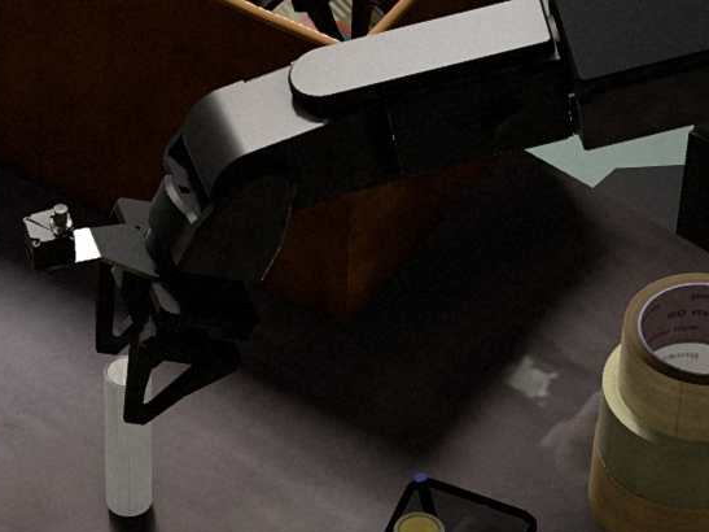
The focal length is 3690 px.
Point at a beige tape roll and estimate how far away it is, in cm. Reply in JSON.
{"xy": [679, 395], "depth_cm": 215.6}
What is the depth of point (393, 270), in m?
2.42
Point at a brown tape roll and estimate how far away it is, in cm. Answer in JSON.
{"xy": [611, 502], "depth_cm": 223.9}
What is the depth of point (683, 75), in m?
2.04
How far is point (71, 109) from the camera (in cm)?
241.5
